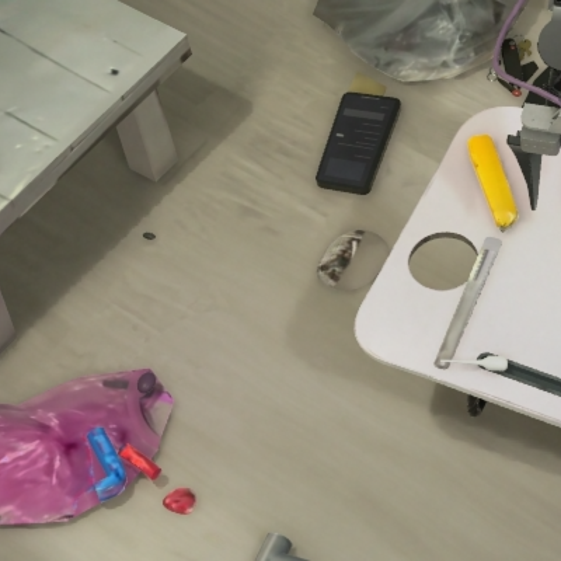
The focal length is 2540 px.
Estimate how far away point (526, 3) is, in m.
3.522
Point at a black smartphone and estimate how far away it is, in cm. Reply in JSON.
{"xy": [366, 121], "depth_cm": 347.8}
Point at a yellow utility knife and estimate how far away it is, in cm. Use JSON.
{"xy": [494, 171], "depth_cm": 308.4}
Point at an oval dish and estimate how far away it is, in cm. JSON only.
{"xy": [359, 261], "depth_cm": 334.5}
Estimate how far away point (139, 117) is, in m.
3.361
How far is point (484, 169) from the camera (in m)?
3.088
